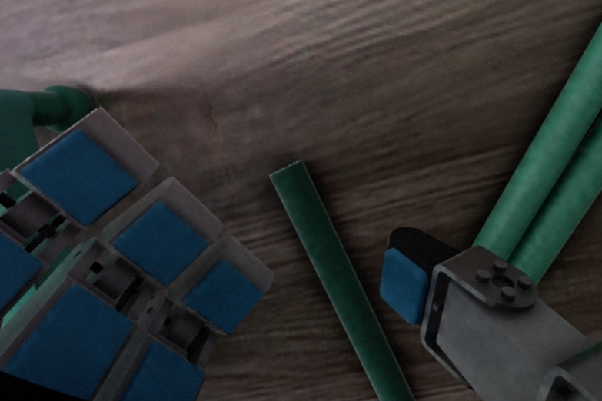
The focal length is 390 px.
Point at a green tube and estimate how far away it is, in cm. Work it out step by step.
Location: (294, 203)
Endpoints: (328, 296), (359, 281)
Span in the image = √((359 - 328)² + (296 - 281)²) = 34 px
Real span ≈ 2.0 cm
Distance = focal length · real span / span in the image = 390 · 2.0 / 34 = 22.9 cm
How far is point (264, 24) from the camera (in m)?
0.231
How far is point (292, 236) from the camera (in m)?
0.246
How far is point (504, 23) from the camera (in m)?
0.215
